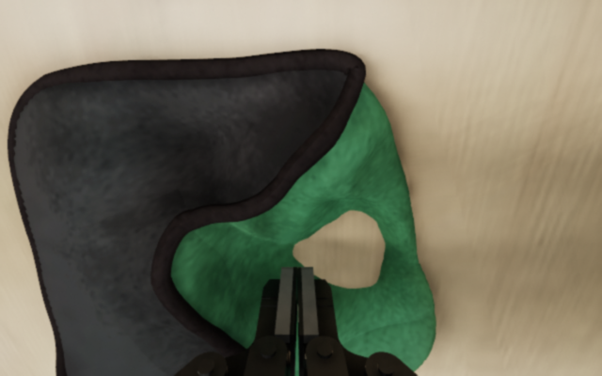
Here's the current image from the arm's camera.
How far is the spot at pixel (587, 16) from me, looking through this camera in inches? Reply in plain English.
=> Roughly 4.8 in.
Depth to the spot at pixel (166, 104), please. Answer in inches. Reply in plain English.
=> Depth: 5.1 in.
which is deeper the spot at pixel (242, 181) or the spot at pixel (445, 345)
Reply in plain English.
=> The spot at pixel (445, 345) sits farther back.
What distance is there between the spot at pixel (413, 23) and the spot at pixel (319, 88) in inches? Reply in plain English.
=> It comes to 1.6 in.
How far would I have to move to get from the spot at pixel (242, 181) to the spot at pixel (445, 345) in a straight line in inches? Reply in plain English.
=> About 6.2 in.
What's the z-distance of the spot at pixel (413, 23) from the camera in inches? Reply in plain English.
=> Roughly 4.9 in from the viewpoint.
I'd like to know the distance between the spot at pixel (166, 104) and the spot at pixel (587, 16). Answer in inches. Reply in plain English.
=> They're about 6.1 in apart.
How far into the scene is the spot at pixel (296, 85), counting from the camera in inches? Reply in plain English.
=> 5.1 in from the camera.
